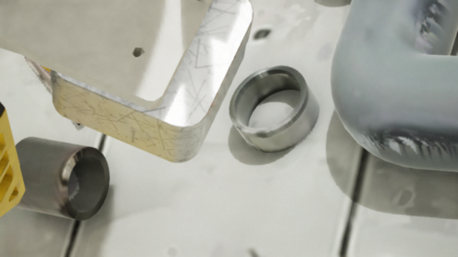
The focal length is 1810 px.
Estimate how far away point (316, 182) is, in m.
0.570
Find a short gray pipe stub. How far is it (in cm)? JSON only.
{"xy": [77, 171], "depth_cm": 60.8}
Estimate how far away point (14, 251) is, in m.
0.607
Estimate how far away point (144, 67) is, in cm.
44.1
